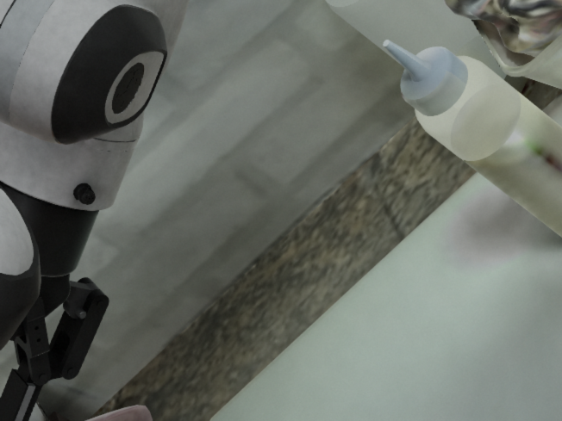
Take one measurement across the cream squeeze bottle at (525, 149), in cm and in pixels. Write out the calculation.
Real size: about 5.6 cm
Edges: (496, 186), (551, 118)
Size in pixels = sqrt((551 - 496)^2 + (186 - 118)^2) = 87 px
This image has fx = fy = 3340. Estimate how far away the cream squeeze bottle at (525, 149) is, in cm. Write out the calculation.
Depth = focal length * real size / size in pixels = 3340 * 5.6 / 87 = 215.0 cm
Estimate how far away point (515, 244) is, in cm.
223.7
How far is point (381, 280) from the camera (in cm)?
230.3
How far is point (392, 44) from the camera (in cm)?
206.9
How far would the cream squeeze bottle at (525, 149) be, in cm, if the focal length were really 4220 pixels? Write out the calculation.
Depth = focal length * real size / size in pixels = 4220 * 5.6 / 87 = 271.6 cm
